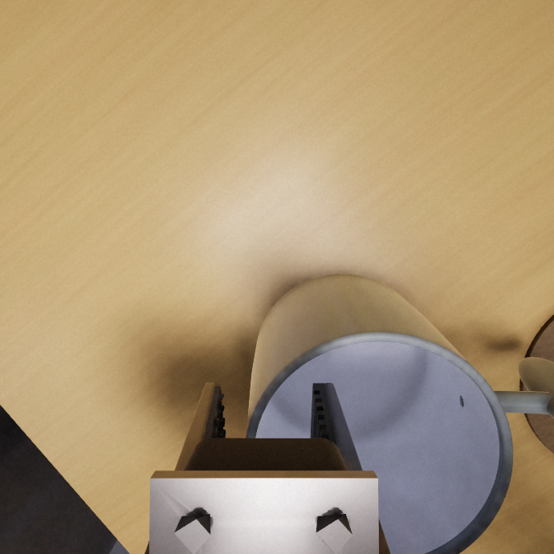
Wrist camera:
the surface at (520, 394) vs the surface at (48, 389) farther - the surface at (48, 389)
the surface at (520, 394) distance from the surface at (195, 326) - 15.0 cm
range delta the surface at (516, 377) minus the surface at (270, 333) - 4.6 cm
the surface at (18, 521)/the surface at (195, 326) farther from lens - the surface at (18, 521)
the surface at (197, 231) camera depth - 20.2 cm
